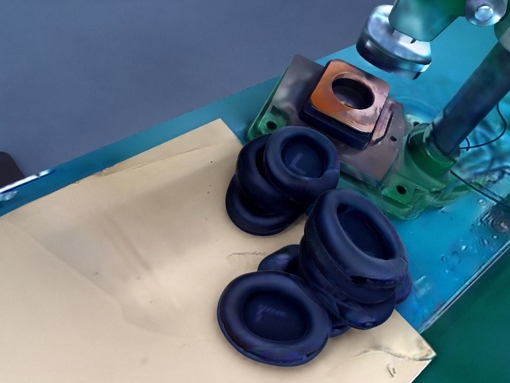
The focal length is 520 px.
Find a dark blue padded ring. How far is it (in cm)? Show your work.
Position in the image: (260, 324)
Endpoints: (217, 303), (330, 331)
Apparent span = √((330 − 217)² + (331 − 303)²) = 116 px
Physical span ≈ 9.9 cm
Depth = focal length × physical span / apparent span = 520 × 9.9 / 116 = 44.4 cm
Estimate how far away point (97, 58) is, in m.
1.612
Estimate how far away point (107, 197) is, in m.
0.500
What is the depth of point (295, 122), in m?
0.580
